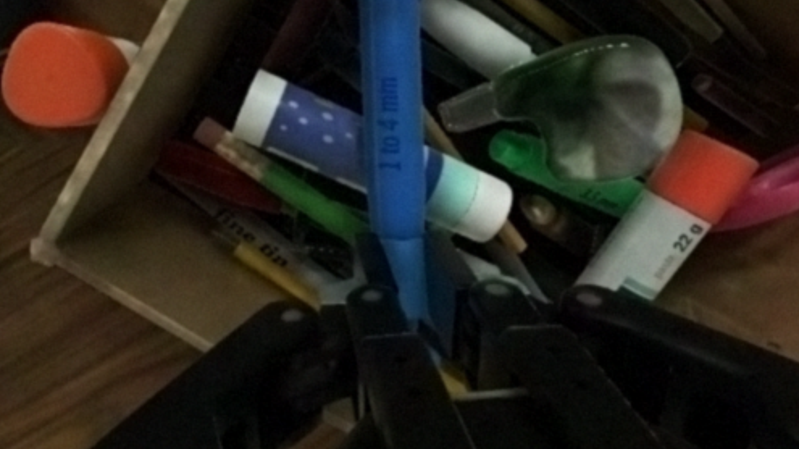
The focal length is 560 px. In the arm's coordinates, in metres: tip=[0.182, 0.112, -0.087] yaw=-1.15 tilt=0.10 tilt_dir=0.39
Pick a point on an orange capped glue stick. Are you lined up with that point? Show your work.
Orange capped glue stick: at (659, 231)
Spot straight below the gripper: (394, 256)
Offset right in the picture ~ 0.104 m
Offset up in the picture ~ -0.006 m, after correcting for the viewing angle (in raw pixels, the point is above the landing spot)
Picture right, in the arm's axes = (cos(yaw), sin(yaw)) = (cos(-1.15), sin(-1.15)) = (0.408, -0.913)
Picture up, in the arm's axes = (-sin(yaw), cos(yaw)) = (0.913, 0.408)
Move = offset right * picture right + offset up * picture up = 0.104 * (0.408, -0.913) + (-0.006) * (0.913, 0.408) = (0.037, -0.097) m
Goal = tip + move = (0.182, 0.112) + (0.037, -0.097) = (0.219, 0.015) m
Length of the move = sqrt(0.037**2 + (-0.097)**2) = 0.104 m
Lined up (within 0.02 m)? 0.104 >= 0.02, so no
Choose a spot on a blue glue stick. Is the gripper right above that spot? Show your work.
Blue glue stick: at (289, 110)
Spot straight below the gripper: (394, 256)
Offset right in the picture ~ -0.030 m
Offset up in the picture ~ 0.046 m
Picture right, in the arm's axes = (cos(yaw), sin(yaw)) = (cos(-1.15), sin(-1.15)) = (0.408, -0.913)
Picture up, in the arm's axes = (-sin(yaw), cos(yaw)) = (0.913, 0.408)
Move = offset right * picture right + offset up * picture up = -0.030 * (0.408, -0.913) + 0.046 * (0.913, 0.408) = (0.030, 0.046) m
Goal = tip + move = (0.182, 0.112) + (0.030, 0.046) = (0.212, 0.158) m
Length of the move = sqrt(0.030**2 + 0.046**2) = 0.055 m
Lined up (within 0.02 m)? 0.055 >= 0.02, so no
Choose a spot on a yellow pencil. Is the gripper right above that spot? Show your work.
Yellow pencil: at (548, 16)
Spot straight below the gripper: (394, 256)
Offset right in the picture ~ 0.064 m
Offset up in the picture ~ 0.073 m
Picture right, in the arm's axes = (cos(yaw), sin(yaw)) = (cos(-1.15), sin(-1.15)) = (0.408, -0.913)
Picture up, in the arm's axes = (-sin(yaw), cos(yaw)) = (0.913, 0.408)
Move = offset right * picture right + offset up * picture up = 0.064 * (0.408, -0.913) + 0.073 * (0.913, 0.408) = (0.093, -0.029) m
Goal = tip + move = (0.182, 0.112) + (0.093, -0.029) = (0.275, 0.083) m
Length of the move = sqrt(0.093**2 + (-0.029)**2) = 0.097 m
Lined up (within 0.02 m)? 0.097 >= 0.02, so no
